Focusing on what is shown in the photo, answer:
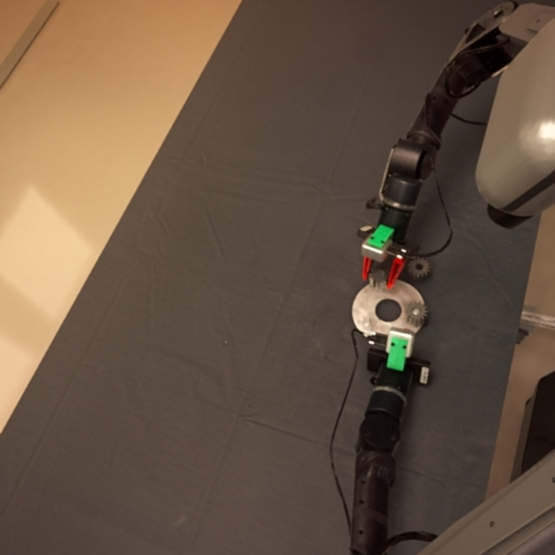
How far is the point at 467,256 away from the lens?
1197 millimetres

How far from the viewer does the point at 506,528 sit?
604mm

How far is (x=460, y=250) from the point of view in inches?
47.52

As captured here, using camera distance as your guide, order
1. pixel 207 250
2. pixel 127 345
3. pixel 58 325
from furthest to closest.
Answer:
pixel 58 325 → pixel 207 250 → pixel 127 345

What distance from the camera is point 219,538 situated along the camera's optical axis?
1.022 metres

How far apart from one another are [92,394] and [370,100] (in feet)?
3.001

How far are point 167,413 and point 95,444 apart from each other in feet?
0.480

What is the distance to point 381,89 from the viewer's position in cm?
146.0

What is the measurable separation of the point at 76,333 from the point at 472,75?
930 millimetres

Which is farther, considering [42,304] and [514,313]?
[42,304]

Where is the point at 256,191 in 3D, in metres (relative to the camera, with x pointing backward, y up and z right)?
(-1.377, 0.196, -0.047)

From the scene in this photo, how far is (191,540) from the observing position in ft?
3.374

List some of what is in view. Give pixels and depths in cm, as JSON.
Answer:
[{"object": "silver gear", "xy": [380, 280], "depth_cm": 114.1}]

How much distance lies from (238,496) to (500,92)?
775 millimetres

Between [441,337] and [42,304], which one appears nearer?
[441,337]

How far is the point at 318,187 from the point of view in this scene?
1350mm

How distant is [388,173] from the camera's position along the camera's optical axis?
3.564 feet

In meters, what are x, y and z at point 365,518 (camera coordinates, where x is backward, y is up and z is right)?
(-0.859, -0.341, 0.124)
